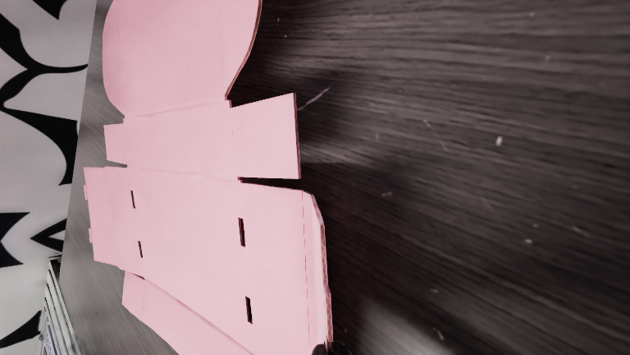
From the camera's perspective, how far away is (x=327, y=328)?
7.5 centimetres

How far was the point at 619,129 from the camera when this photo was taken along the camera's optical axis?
7.3 centimetres

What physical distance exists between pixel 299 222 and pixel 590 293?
3.65 inches

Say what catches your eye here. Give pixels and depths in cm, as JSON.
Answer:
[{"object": "pink box", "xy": [198, 200], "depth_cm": 16.5}]

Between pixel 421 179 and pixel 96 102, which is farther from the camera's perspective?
pixel 96 102

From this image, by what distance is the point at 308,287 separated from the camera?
11.8 centimetres

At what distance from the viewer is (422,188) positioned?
103 mm

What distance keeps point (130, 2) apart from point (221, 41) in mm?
128

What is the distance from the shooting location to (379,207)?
114 mm

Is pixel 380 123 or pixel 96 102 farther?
pixel 96 102

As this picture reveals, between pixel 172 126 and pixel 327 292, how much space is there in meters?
0.149

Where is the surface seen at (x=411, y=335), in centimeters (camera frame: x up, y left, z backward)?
(-6.0, -3.7, -10.4)

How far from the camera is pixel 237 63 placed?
4.57 inches

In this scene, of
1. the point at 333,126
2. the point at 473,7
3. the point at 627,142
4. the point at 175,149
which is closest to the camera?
the point at 627,142

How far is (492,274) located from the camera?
89 millimetres

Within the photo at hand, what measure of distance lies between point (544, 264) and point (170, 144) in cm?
19.5

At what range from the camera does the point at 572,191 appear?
7.8 cm

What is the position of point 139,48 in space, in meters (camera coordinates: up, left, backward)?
(0.090, 0.123, -0.190)
